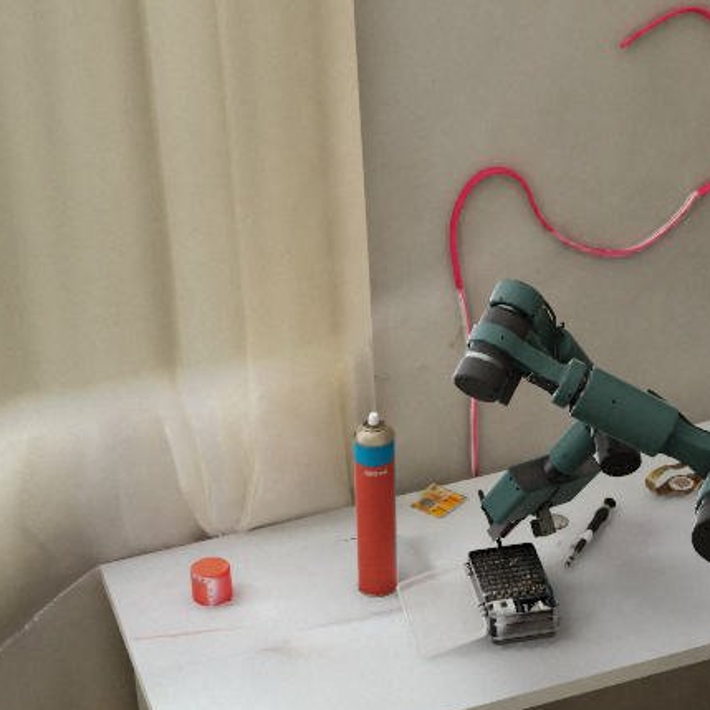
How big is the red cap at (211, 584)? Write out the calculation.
Real span ≈ 6.5 cm
Opposite edges: (211, 558), (211, 605)
Span in pixels = 605 - 558 = 47 px
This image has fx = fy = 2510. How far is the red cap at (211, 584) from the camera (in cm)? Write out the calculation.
Depth = focal length · real span / span in pixels = 2510 · 6.5 / 47 = 347.1 cm
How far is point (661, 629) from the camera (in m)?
3.314
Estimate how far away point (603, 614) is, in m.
3.346
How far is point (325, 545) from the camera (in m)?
3.503
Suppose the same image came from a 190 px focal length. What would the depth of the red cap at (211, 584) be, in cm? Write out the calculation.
Depth = focal length · real span / span in pixels = 190 · 6.5 / 47 = 26.3 cm
